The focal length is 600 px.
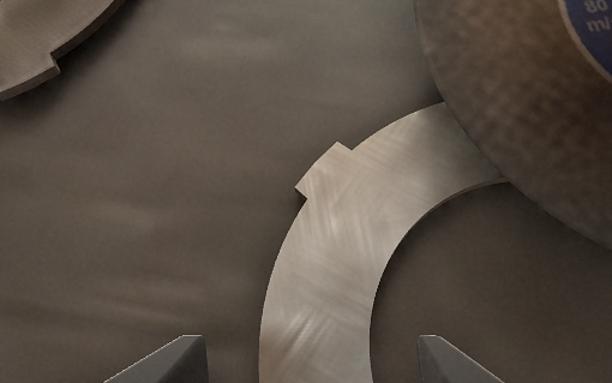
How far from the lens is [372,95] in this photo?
0.117 metres

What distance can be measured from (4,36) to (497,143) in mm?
95

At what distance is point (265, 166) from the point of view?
0.368 ft

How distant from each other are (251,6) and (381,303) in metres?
0.068

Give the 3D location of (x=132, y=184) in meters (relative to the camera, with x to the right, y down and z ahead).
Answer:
(-0.032, -0.001, 0.111)

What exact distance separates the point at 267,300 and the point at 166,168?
3.2 cm

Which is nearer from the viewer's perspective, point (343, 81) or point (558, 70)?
point (558, 70)

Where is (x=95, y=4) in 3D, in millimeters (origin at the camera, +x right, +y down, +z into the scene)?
(-42, -38, 121)

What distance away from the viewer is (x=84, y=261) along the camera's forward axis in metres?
0.106

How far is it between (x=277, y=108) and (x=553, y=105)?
0.167 feet

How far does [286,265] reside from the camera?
0.334 feet

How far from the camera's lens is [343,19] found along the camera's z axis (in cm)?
12.5

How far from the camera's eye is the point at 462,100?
3.65 inches

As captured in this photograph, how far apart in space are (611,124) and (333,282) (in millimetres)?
51

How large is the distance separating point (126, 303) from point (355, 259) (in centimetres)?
4.0

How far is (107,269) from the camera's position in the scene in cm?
10.5

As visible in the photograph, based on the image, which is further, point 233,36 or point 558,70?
point 233,36

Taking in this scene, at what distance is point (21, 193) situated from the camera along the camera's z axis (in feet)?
0.365

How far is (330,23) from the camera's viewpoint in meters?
0.124

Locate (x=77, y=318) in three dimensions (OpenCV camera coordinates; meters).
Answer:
(-0.038, 0.021, 0.102)

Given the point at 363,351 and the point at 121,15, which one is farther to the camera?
the point at 121,15
